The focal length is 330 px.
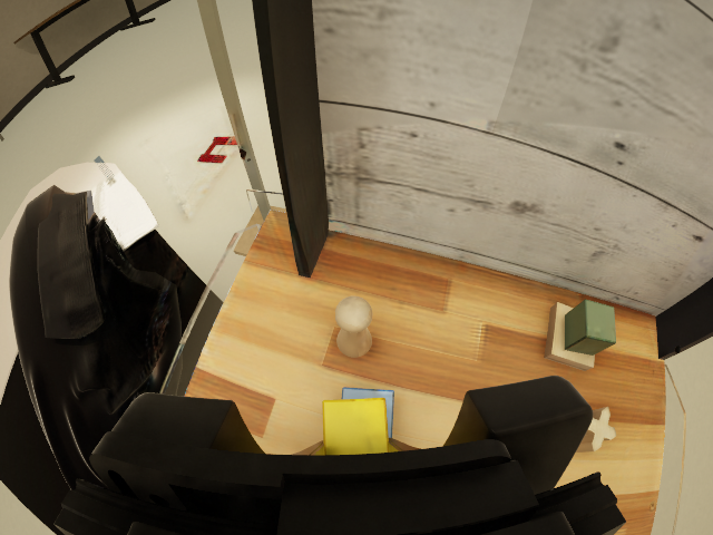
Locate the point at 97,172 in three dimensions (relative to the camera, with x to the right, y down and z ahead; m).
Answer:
(-0.415, -0.153, 0.389)

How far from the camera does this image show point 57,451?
0.559 feet

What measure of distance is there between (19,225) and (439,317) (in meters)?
0.623

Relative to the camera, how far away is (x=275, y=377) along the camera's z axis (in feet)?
0.675

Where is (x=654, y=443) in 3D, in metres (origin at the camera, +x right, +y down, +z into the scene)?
(0.253, 0.149, 0.163)

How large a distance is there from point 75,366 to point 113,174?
0.303 meters

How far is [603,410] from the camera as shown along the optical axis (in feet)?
0.532

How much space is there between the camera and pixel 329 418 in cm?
13.4

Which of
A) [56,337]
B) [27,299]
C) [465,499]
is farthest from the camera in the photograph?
[27,299]

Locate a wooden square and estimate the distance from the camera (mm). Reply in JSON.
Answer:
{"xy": [564, 357], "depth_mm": 197}

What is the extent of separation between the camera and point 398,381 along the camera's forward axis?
0.205 metres

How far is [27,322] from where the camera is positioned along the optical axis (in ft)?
0.775

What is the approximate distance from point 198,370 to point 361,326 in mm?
129

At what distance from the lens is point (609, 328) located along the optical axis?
0.175 m

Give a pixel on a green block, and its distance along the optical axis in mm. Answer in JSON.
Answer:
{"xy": [595, 338], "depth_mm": 172}

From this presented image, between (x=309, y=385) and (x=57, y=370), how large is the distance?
269mm

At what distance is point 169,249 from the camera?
0.369 m

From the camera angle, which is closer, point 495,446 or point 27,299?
point 495,446

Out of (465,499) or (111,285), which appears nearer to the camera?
(465,499)
